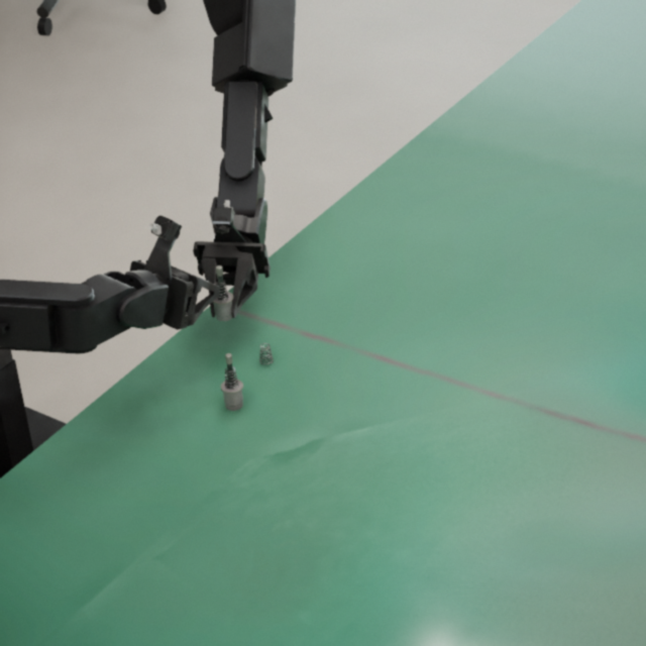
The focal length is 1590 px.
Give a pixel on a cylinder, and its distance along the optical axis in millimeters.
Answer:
(222, 309), 2193 millimeters

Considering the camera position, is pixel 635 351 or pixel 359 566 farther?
pixel 635 351

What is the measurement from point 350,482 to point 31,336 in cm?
43.6

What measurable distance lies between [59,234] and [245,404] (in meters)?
1.963

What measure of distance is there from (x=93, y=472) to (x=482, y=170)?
927 mm

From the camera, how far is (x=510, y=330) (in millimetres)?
2250

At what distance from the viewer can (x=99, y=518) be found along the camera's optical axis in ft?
6.460

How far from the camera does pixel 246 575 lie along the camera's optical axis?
1870 millimetres

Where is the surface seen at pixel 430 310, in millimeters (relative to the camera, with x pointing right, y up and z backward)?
(155, 18, -2303)

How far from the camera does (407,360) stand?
7.233 ft

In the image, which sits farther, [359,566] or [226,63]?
[226,63]

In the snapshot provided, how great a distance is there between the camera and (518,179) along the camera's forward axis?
260.2 cm

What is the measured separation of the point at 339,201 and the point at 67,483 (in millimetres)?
765

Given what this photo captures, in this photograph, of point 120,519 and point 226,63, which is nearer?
point 120,519

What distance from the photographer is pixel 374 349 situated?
7.318ft

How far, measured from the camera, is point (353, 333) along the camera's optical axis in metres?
2.266

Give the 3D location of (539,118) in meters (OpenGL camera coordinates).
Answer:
(0.376, 0.355, -2.771)

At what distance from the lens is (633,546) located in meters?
1.874
